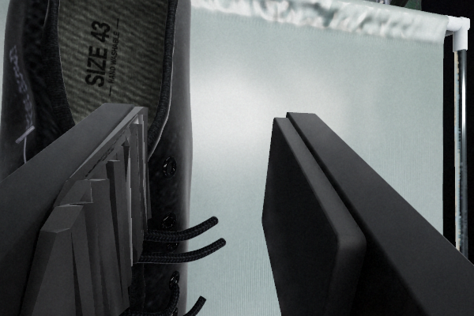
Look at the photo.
### How far is the surface at column 457, row 91 beyond where the jaws currently end, along the gripper axis, in centimetres?
Something like 27 cm.

### What's the left/right, up/down, in/out move that gets the jaws onto the surface at column 457, row 33, in centimetres?
Head 24 cm to the right, 1 cm up and 29 cm forward.

### Fingertips to the surface at column 330, row 117: how far, in centimetres?
I'd put it at 22 cm.

### which way to nudge the arm for the surface at column 457, row 91, left or right
Right, as far as I can tell.

